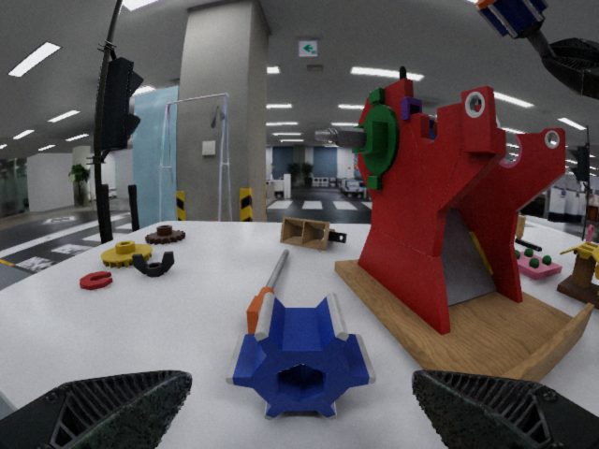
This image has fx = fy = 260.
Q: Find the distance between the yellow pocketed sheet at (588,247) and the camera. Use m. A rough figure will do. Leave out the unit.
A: 0.18
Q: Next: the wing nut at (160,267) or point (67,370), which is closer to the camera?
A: point (67,370)
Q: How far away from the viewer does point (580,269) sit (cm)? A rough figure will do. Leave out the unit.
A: 19
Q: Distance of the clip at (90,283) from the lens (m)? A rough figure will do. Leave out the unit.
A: 0.23
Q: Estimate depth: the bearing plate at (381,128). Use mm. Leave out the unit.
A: 216
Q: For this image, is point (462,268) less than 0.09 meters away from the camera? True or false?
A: False.
